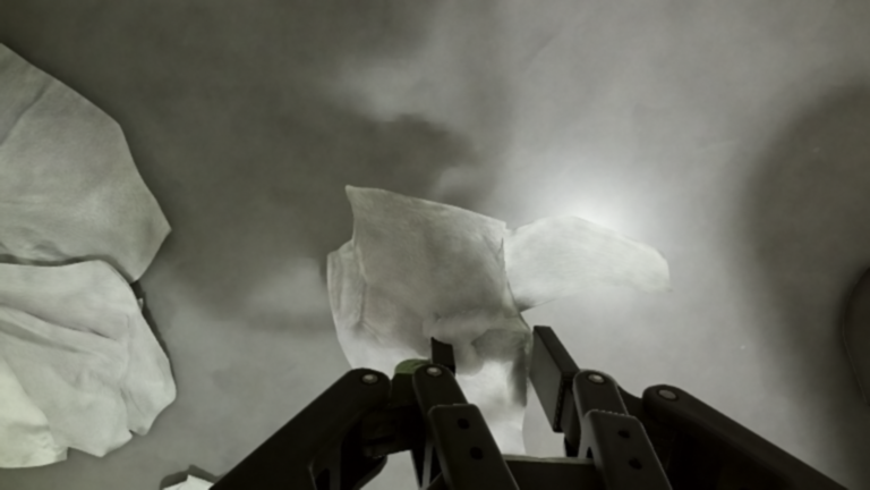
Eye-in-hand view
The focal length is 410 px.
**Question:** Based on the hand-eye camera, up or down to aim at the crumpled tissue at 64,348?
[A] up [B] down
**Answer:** [B]

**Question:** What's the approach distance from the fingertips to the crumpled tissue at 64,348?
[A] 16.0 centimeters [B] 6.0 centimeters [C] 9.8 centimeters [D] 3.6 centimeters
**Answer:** [C]

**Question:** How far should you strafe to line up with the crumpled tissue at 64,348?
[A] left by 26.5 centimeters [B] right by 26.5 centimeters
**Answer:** [A]

